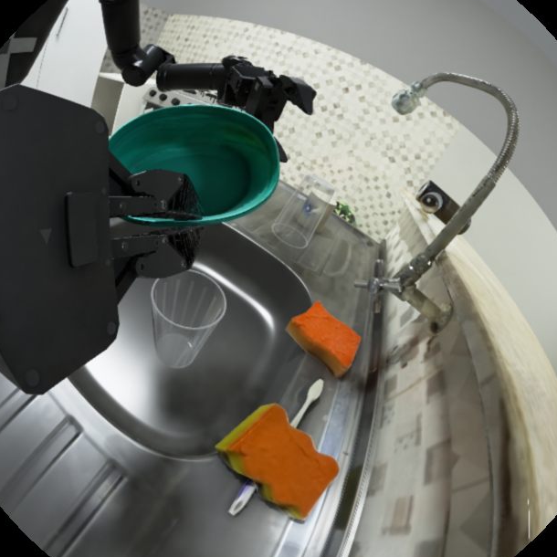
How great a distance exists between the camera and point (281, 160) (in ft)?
1.24

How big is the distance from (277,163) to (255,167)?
4.4cm

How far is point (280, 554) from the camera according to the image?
0.400 feet

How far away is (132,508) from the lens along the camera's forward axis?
11.3cm

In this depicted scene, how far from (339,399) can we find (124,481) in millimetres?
255

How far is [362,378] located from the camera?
1.024 feet

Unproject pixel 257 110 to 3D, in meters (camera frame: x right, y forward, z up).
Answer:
(-0.039, 0.370, 0.295)

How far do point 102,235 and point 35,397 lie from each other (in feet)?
0.69

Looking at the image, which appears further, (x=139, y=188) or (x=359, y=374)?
(x=359, y=374)

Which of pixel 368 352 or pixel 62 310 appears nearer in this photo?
pixel 62 310

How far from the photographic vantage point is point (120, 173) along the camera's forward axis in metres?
0.09

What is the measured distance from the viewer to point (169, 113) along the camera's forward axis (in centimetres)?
15.4

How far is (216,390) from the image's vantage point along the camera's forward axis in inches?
13.13

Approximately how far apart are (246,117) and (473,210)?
0.23m

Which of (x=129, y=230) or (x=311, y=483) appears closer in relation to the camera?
(x=311, y=483)

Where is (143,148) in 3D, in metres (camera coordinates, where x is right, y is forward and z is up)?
(-0.124, 0.185, 0.119)

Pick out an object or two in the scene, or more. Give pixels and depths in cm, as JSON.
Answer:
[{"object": "white toothbrush", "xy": [246, 490], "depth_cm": 15.9}, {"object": "tap handle", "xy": [378, 282], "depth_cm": 22.5}, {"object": "ribbed glass", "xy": [176, 302], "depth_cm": 33.0}, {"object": "orange sponge", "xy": [286, 458], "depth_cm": 17.7}]

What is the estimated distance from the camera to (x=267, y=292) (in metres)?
0.49
